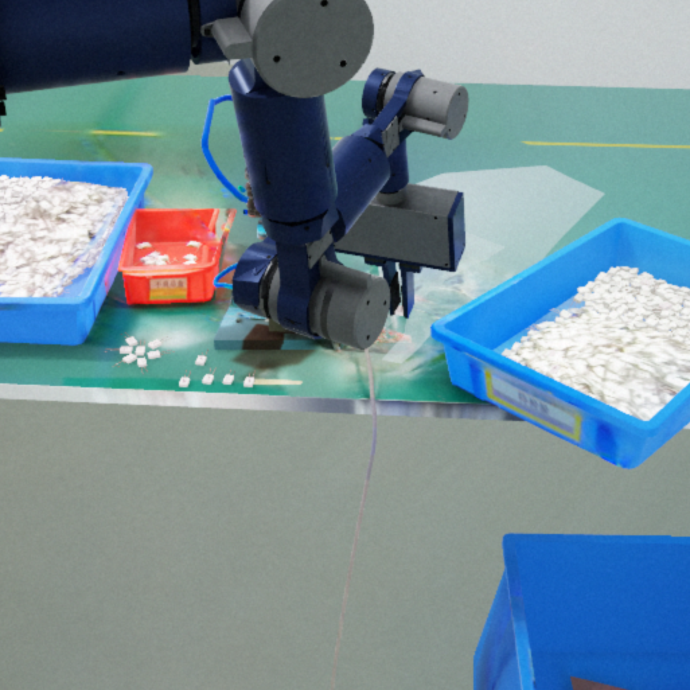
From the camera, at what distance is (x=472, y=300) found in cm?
145.8

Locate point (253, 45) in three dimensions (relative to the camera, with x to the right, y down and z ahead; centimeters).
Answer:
(-5.2, -17.0, 65.7)

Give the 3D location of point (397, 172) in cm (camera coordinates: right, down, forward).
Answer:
(5.5, -18.2, 122.3)

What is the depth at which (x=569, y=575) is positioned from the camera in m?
1.66

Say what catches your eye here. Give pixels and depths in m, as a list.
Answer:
- blue bin (603, 424): 1.293 m
- red bin (211, 225): 1.745 m

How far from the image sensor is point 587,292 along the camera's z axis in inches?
63.33

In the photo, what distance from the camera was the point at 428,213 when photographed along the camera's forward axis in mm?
1243

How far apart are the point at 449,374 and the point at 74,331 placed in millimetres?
491

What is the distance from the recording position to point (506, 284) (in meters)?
1.49

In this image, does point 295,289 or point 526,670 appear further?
point 526,670

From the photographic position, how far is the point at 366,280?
92.7cm

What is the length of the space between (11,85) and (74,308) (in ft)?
2.75

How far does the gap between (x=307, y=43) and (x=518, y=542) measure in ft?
3.60

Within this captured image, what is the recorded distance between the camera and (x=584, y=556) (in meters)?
1.64

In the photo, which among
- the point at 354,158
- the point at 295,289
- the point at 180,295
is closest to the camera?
the point at 295,289

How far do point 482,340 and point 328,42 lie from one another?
0.85 metres

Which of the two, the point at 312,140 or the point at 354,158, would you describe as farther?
the point at 354,158

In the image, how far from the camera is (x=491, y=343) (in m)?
1.50
